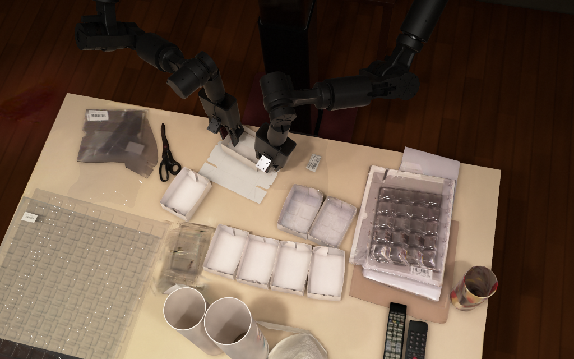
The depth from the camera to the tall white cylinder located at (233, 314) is 4.2 ft.
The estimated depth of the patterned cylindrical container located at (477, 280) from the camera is 4.7 ft.
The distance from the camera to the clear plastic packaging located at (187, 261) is 4.9 ft.
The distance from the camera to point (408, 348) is 4.7 ft.
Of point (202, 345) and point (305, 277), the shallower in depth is point (202, 345).
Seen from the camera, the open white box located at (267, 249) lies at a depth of 5.2 ft.
